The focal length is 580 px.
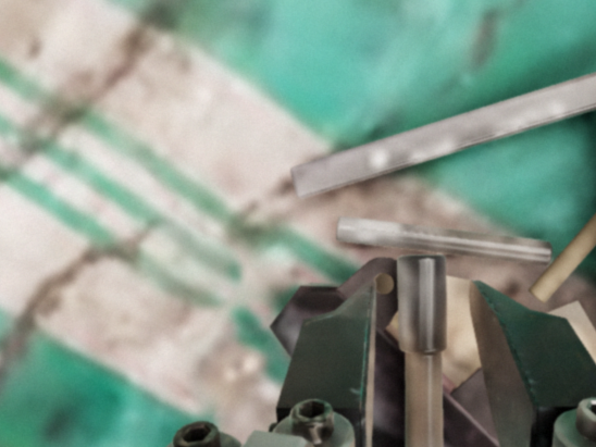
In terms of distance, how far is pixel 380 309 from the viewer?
14.7cm

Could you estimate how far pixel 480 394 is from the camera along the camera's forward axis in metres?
0.14

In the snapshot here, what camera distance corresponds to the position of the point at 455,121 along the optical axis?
0.481 feet

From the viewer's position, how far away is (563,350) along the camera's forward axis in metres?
0.09

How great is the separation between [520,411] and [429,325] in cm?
5.2

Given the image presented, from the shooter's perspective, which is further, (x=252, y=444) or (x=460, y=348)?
(x=460, y=348)

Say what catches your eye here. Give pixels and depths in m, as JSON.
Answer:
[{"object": "twig", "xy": [574, 257], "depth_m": 0.147}, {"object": "thin bolt", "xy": [532, 256], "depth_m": 0.147}]

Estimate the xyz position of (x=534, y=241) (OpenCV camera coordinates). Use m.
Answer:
(0.064, 0.005, 0.148)

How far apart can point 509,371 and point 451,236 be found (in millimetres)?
66

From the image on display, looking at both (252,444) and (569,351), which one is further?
(569,351)

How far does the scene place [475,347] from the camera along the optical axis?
0.492 feet

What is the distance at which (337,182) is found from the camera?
0.508 ft

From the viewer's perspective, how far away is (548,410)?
73 mm

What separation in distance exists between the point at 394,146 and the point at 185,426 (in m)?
0.10

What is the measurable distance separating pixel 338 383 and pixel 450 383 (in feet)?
0.25

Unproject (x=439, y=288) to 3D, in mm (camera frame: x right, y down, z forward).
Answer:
(34, 16, 134)

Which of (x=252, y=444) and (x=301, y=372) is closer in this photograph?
(x=252, y=444)

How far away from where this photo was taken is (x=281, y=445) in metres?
0.06
